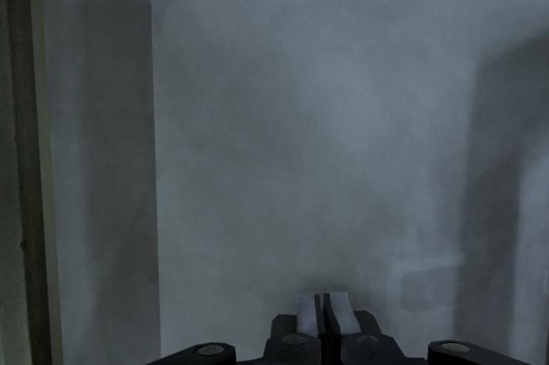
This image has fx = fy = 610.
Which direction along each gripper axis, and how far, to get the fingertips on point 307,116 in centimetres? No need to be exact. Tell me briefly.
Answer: That's 0 cm to the left, 6 cm up and 3 cm forward.
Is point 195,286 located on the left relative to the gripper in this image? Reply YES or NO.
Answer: YES
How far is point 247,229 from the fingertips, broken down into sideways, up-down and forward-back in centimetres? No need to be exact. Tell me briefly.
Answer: Estimate: 2 cm to the left, 2 cm up and 4 cm forward.
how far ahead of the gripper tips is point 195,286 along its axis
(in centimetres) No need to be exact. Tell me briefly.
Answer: Roughly 5 cm.
